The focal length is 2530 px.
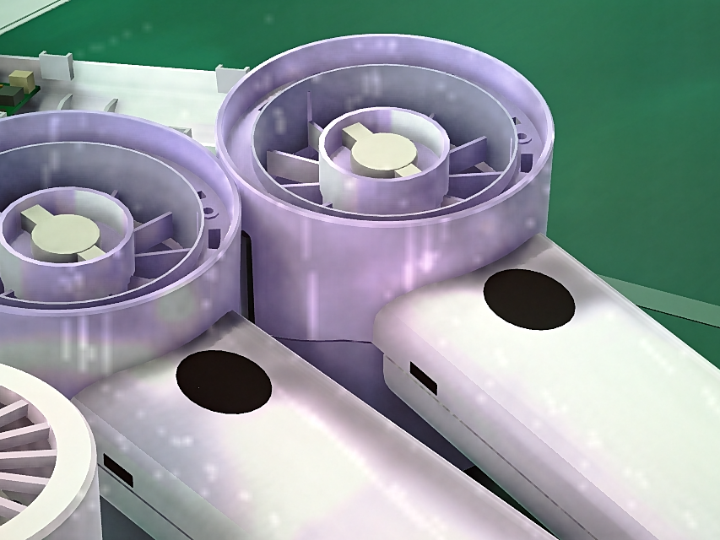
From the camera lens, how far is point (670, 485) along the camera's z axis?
1.378ft

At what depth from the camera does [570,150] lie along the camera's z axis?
2.051ft

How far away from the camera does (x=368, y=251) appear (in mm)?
457

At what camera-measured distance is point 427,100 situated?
1.649ft

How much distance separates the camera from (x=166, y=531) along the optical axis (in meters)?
0.43

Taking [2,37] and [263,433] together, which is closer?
[263,433]

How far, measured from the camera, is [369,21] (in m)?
0.71

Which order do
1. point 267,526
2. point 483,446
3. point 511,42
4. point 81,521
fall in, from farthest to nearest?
point 511,42 → point 483,446 → point 267,526 → point 81,521

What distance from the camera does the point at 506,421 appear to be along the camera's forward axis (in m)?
0.44

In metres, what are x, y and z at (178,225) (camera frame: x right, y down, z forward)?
(-0.034, -0.008, 0.480)

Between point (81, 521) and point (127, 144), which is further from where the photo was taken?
point (127, 144)

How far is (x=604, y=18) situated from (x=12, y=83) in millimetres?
170

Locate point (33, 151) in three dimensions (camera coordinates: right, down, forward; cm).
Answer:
(-6.2, -2.2, 48.0)

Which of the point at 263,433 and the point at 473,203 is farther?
the point at 473,203

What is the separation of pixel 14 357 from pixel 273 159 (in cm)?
7.9

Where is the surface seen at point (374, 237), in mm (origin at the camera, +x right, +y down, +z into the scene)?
(3, -6, 455)

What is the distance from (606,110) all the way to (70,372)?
240 mm

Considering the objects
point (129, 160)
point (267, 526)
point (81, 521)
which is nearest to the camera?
point (81, 521)

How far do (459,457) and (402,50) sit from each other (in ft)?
0.27

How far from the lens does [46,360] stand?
1.441 ft

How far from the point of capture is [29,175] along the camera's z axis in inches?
19.00

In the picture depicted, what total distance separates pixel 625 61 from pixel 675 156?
0.203ft

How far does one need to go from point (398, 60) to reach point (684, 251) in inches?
3.98
